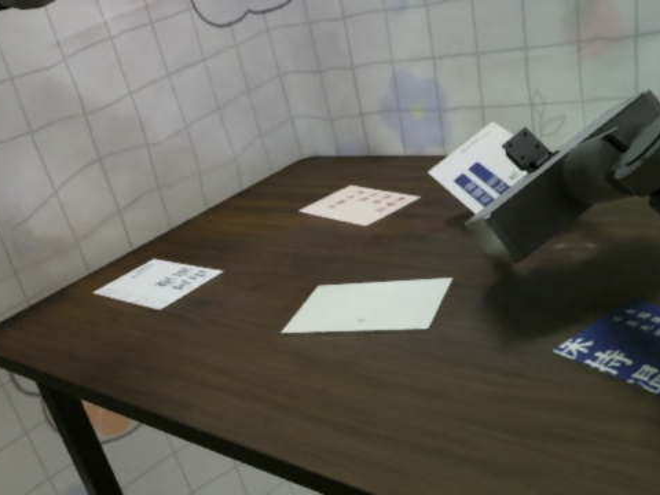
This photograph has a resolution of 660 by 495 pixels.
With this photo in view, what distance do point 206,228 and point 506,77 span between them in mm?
446

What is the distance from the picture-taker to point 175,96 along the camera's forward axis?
1.04 metres

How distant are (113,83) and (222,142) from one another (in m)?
0.20

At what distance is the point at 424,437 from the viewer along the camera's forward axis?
51.8cm

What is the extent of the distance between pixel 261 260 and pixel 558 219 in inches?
15.91

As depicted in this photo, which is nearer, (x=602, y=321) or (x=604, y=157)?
(x=604, y=157)

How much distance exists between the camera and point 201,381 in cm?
66.9

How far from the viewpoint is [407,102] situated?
1097mm

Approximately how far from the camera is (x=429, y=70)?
1.05 metres

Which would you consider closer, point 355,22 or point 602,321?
point 602,321

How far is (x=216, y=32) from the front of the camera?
1.09 m

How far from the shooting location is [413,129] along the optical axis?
1.11m

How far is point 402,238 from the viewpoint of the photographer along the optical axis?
84.9 cm

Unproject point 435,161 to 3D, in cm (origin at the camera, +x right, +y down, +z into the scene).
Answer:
(14.8, -12.1, 107.5)

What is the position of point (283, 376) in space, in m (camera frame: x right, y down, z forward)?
(-0.038, 0.107, 0.642)

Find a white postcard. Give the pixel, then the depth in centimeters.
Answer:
(355, 198), 101.0 centimeters

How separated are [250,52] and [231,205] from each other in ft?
0.76

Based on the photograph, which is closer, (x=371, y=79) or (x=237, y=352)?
(x=237, y=352)
